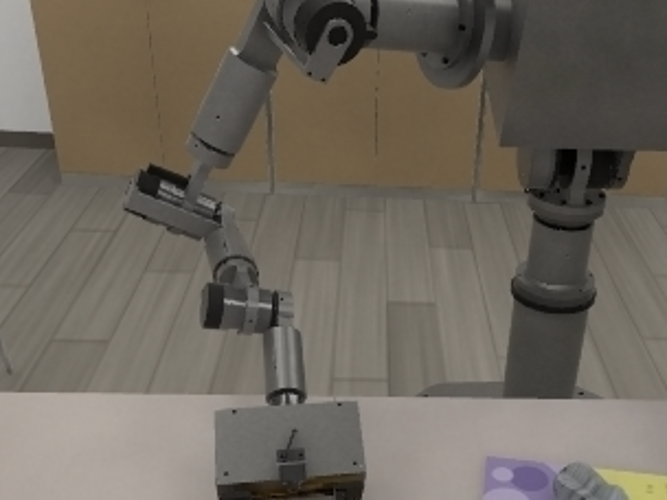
(1) What's the camera's distance to the surface at column 494, row 435 in meters? Leave out the unit.
Solution: 0.996
(2) The surface at column 543, row 257 is further than the surface at column 137, row 463 by how much in meters? Leave out the unit.
Solution: 0.403
(3) Say the depth of the surface at column 527, row 165. (in meters) Leave out the unit.
Solution: 1.303
(4) what is distance of the surface at column 562, row 419 to the camera
(in meters) Leave out the unit.
Solution: 1.021
(5) How much distance lies between the surface at column 527, row 165 and the surface at column 494, row 435, point to point in meters? Leave out the unit.
Solution: 0.475
